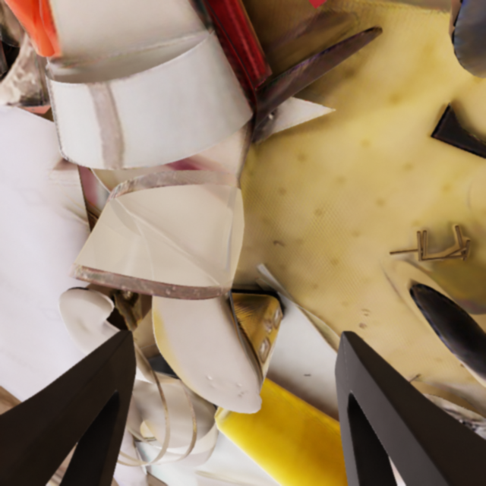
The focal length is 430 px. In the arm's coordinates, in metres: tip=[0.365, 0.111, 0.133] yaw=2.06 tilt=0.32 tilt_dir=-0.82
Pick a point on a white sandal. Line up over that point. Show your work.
White sandal: pixel (190, 141)
Where the gripper would land: (335, 142)
Offset right in the picture ≈ -0.047 m
Offset up in the picture ≈ 0.023 m
Picture right, in the arm's axes = (cos(yaw), sin(yaw)) = (cos(2.06), sin(2.06)) = (-0.470, 0.883)
Picture up, in the arm's axes = (-sin(yaw), cos(yaw)) = (-0.883, -0.470)
Move = offset right * picture right + offset up * picture up = -0.047 * (-0.470, 0.883) + 0.023 * (-0.883, -0.470) = (0.002, -0.052) m
New position = tip + move = (0.365, 0.111) + (0.002, -0.052) = (0.367, 0.059) m
Distance to move = sqrt(0.002^2 + (-0.052)^2) = 0.052 m
Lined up before the move (within 0.02 m)? 0.052 >= 0.02, so no
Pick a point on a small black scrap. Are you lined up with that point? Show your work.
Small black scrap: pixel (459, 135)
Where the gripper would land: (335, 142)
Offset right in the picture ≈ 0.057 m
Offset up in the picture ≈ 0.014 m
Picture right, in the arm's axes = (cos(yaw), sin(yaw)) = (cos(2.06), sin(2.06)) = (-0.470, 0.883)
Picture up, in the arm's axes = (-sin(yaw), cos(yaw)) = (-0.883, -0.470)
Move = offset right * picture right + offset up * picture up = 0.057 * (-0.470, 0.883) + 0.014 * (-0.883, -0.470) = (-0.039, 0.044) m
New position = tip + move = (0.365, 0.111) + (-0.039, 0.044) = (0.326, 0.155) m
Distance to move = sqrt((-0.039)^2 + 0.044^2) = 0.059 m
Lined up (within 0.02 m)? 0.059 >= 0.02, so no
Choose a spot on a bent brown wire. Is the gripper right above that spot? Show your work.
Bent brown wire: pixel (465, 249)
Where the gripper would land: (335, 142)
Offset right in the picture ≈ 0.078 m
Offset up in the picture ≈ -0.047 m
Picture right, in the arm's axes = (cos(yaw), sin(yaw)) = (cos(2.06), sin(2.06)) = (-0.470, 0.883)
Picture up, in the arm's axes = (-sin(yaw), cos(yaw)) = (-0.883, -0.470)
Move = offset right * picture right + offset up * picture up = 0.078 * (-0.470, 0.883) + (-0.047) * (-0.883, -0.470) = (0.005, 0.091) m
New position = tip + move = (0.365, 0.111) + (0.005, 0.091) = (0.370, 0.202) m
Distance to move = sqrt(0.005^2 + 0.091^2) = 0.091 m
Lined up (within 0.02 m)? 0.091 >= 0.02, so no
